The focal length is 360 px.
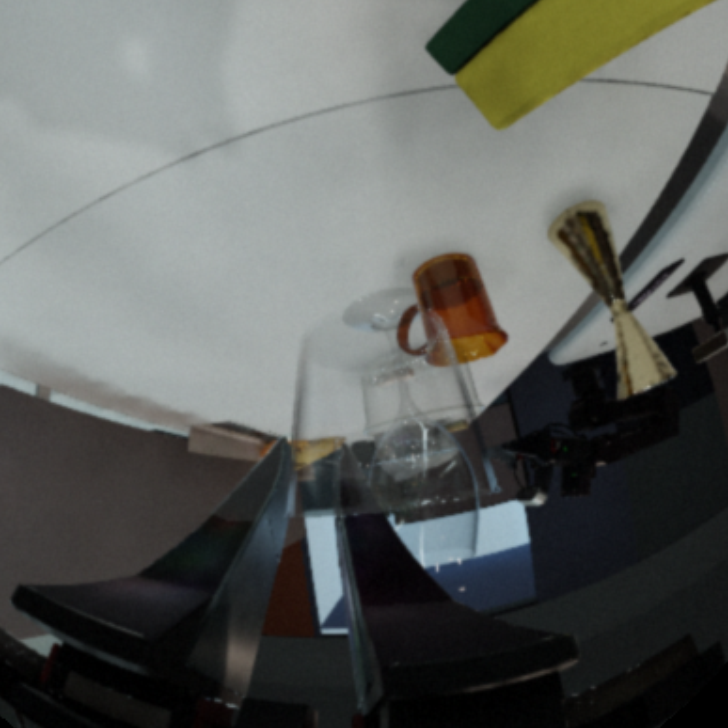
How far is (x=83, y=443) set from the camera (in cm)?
40.1

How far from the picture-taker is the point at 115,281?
0.624 ft

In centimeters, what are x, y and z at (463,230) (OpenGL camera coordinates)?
(6.4, 8.2, -20.8)

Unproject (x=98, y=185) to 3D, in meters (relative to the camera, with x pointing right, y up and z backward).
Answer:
(-0.124, 0.080, -0.119)

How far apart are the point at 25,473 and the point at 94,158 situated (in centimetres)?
41.5

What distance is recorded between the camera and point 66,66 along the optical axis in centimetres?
6.2

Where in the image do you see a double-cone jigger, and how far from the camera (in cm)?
[584,243], 19.5 cm

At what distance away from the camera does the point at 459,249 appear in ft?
0.75

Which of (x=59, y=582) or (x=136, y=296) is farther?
(x=59, y=582)

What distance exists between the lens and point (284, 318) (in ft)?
0.93

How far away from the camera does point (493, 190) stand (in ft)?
0.58

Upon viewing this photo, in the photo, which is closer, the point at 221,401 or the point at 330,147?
the point at 330,147

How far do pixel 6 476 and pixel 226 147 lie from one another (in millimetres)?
446

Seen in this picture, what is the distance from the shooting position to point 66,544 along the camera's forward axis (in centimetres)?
31.6

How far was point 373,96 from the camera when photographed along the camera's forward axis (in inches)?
4.45

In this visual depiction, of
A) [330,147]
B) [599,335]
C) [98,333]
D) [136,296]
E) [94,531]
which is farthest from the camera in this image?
[599,335]

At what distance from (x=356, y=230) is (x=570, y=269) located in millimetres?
213

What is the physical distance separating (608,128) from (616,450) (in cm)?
65.4

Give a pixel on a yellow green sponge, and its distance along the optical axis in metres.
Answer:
[512, 68], 0.046 metres
